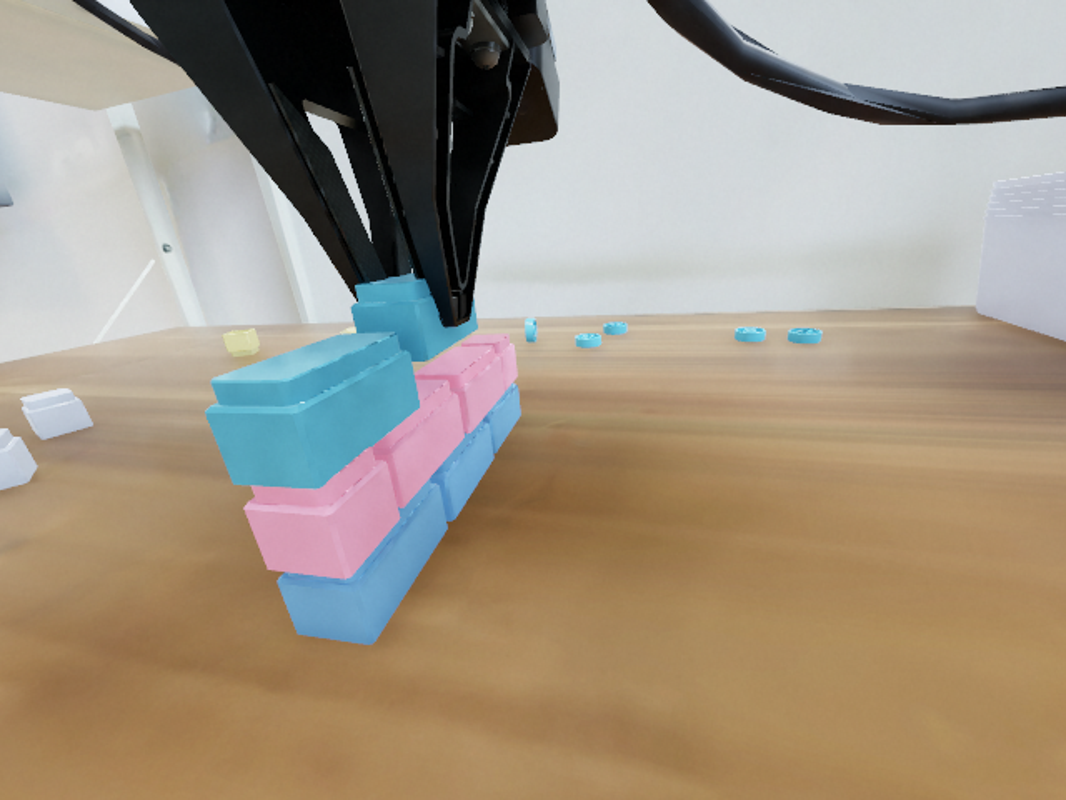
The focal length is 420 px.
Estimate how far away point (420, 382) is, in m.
0.130
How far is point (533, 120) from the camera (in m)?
0.172
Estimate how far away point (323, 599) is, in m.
0.089
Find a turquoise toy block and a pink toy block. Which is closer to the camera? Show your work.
Turquoise toy block: at (342, 390), depth ≈ 8.2 cm
Pink toy block: at (477, 372), depth ≈ 15.0 cm
Compare the depths: 8.2 < 15.0
Closer: turquoise toy block
